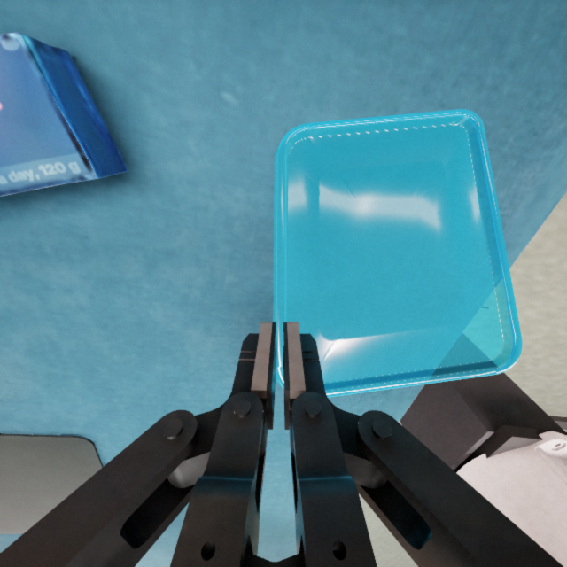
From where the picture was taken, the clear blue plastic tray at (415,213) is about 12.9 cm away.
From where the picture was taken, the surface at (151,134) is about 14.2 cm away.
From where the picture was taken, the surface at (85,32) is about 12.1 cm away.
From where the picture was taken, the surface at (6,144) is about 10.8 cm away.
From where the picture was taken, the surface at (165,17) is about 12.0 cm away.
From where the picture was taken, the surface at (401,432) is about 6.8 cm away.
